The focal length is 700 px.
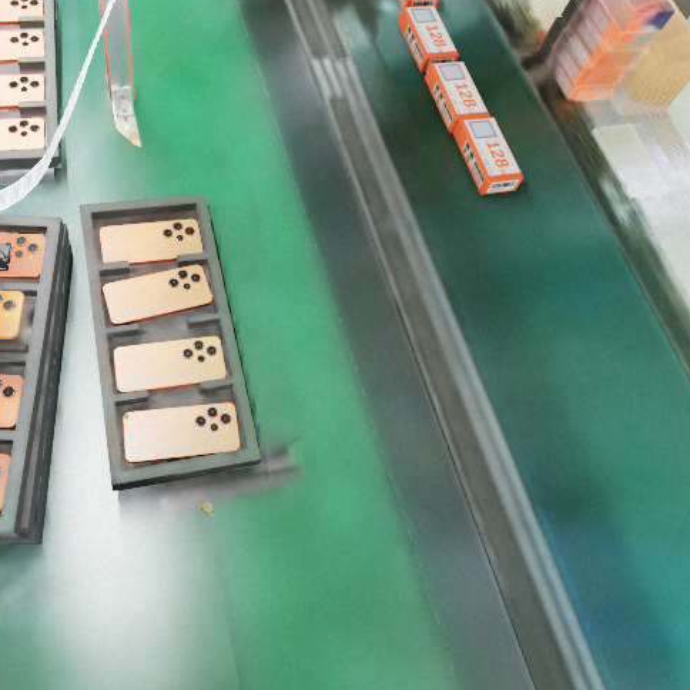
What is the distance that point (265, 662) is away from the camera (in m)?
0.998

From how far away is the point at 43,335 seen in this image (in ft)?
3.226

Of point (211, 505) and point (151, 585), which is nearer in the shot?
point (151, 585)

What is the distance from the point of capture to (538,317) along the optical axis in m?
1.353

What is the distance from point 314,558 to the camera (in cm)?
107.3

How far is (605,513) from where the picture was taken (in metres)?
1.210

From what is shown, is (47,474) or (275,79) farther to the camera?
(275,79)

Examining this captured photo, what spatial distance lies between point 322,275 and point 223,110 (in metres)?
0.430

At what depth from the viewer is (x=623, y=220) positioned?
4.904 ft

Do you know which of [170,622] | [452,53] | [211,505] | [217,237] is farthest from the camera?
[452,53]

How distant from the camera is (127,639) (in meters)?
0.969

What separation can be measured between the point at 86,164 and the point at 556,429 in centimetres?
98.0

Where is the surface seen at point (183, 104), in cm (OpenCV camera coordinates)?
(-33.1, -49.2, 139.4)

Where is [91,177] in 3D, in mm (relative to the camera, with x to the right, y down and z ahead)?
(-476, -315, 1272)

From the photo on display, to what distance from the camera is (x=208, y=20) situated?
151.3cm

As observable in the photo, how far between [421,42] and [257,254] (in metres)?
0.670

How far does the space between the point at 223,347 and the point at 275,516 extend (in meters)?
0.277

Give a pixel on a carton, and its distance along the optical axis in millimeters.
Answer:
[464, 97], 1508 millimeters
